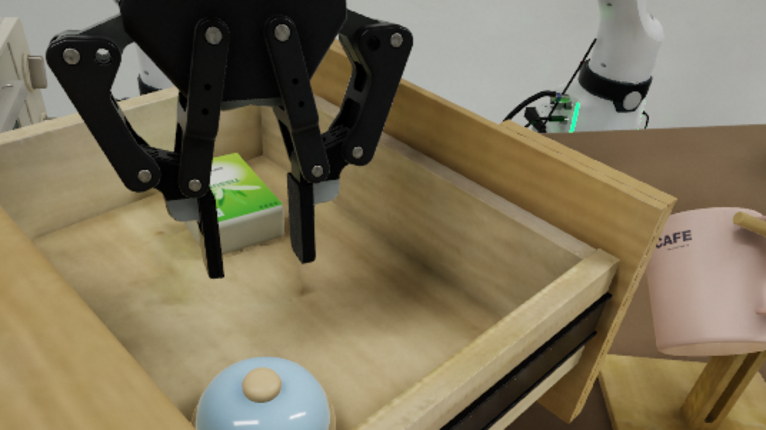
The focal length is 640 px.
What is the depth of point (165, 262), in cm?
38.1
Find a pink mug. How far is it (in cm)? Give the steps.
Position in the image: (692, 297)
Edges: (723, 207), (735, 353)
Size in the image = sqrt((735 - 723)^2 + (353 - 207)^2) = 146 px
Real size: about 10.8 cm
Distance from the camera = focal length * real size / size in the image = 640 * 10.8 / 146 = 47.3 cm
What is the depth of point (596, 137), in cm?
99.7
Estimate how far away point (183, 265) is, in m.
0.38
